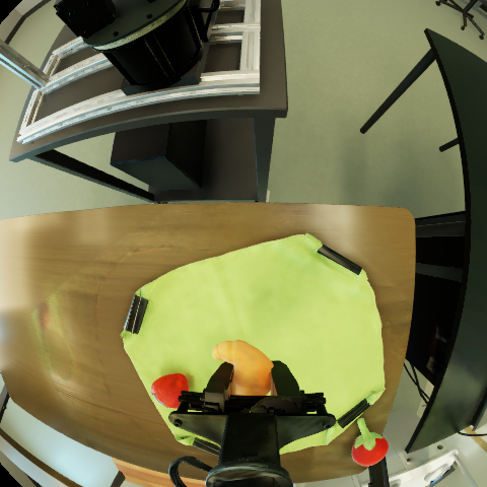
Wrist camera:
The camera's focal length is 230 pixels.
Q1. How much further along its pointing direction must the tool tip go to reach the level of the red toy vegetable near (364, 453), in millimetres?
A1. 22 millimetres

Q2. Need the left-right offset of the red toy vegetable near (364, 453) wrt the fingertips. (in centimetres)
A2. 14.2 centimetres right

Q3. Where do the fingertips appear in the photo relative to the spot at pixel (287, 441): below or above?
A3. above

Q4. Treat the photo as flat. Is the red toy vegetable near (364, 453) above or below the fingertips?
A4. below

